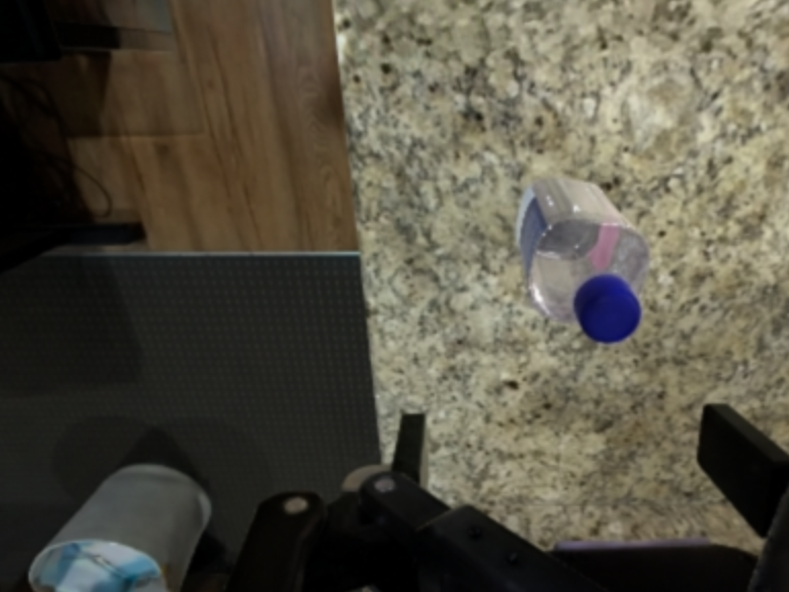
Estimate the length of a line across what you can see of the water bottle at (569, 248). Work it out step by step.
True size ≈ 7.0 cm
Edges: (522, 259), (641, 233)
Size in the image = √((641 - 522)² + (259 - 233)²) = 122 px
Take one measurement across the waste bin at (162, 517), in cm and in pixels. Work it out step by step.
True size ≈ 36.4 cm
Edges: (72, 516), (186, 573)
Size in the image = √((186 - 72)² + (573 - 516)²) = 127 px
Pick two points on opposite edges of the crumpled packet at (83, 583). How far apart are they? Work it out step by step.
True size ≈ 24.1 cm
Edges: (55, 587), (134, 577)
Size in the image = √((134 - 55)² + (587 - 577)²) = 80 px
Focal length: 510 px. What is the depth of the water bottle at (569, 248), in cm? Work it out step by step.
Depth = focal length · true size / size in the image = 510 · 7.0 / 122 = 29.3 cm
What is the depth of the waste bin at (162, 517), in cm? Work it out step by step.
Depth = focal length · true size / size in the image = 510 · 36.4 / 127 = 146.2 cm
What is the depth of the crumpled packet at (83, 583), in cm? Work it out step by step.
Depth = focal length · true size / size in the image = 510 · 24.1 / 80 = 153.6 cm
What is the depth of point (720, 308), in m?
0.436
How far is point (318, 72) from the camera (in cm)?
111.3
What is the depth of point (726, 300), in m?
0.432
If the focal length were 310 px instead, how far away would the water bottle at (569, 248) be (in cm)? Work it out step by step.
Depth = focal length · true size / size in the image = 310 · 7.0 / 122 = 17.8 cm
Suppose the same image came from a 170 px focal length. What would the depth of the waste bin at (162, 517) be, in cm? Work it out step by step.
Depth = focal length · true size / size in the image = 170 · 36.4 / 127 = 48.7 cm
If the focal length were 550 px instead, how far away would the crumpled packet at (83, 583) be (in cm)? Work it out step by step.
Depth = focal length · true size / size in the image = 550 · 24.1 / 80 = 165.7 cm
